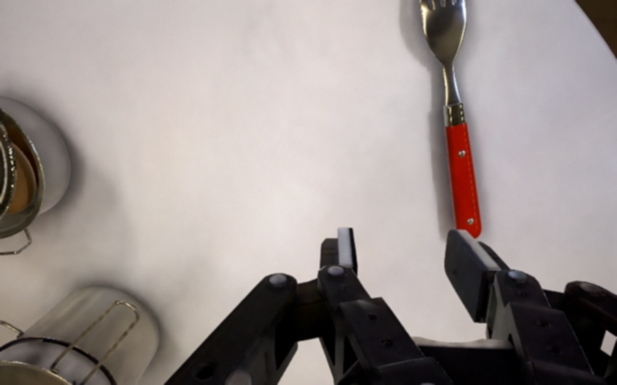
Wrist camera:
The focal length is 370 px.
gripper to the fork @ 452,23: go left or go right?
right
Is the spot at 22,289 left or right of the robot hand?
left
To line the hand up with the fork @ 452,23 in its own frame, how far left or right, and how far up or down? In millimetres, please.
right 43 mm; up 103 mm
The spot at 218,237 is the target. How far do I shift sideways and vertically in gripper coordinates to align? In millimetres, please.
left 116 mm; down 49 mm
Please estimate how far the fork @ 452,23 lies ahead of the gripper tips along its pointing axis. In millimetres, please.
98 mm
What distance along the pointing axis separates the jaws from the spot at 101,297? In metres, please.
0.087 m
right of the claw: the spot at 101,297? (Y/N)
N
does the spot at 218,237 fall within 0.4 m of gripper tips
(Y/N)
Y
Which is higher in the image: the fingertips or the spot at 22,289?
the fingertips
